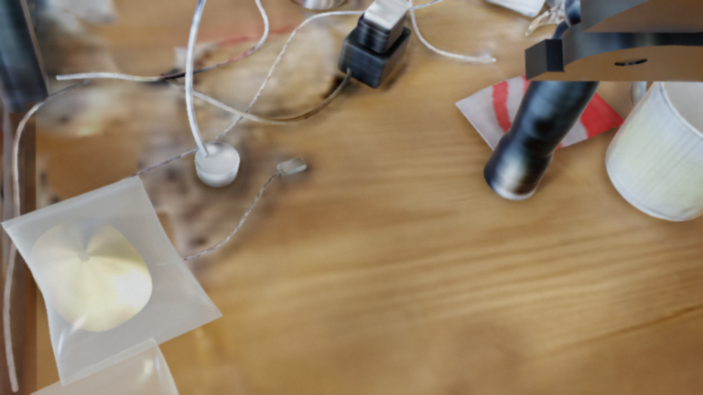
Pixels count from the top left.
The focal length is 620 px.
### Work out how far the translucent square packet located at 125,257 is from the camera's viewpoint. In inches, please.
11.7 in

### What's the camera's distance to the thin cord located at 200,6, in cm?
36.0 cm

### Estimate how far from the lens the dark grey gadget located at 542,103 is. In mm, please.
359 mm

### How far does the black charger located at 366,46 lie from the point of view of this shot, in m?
0.438 m

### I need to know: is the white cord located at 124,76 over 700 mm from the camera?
no

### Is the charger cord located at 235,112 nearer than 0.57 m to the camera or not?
yes

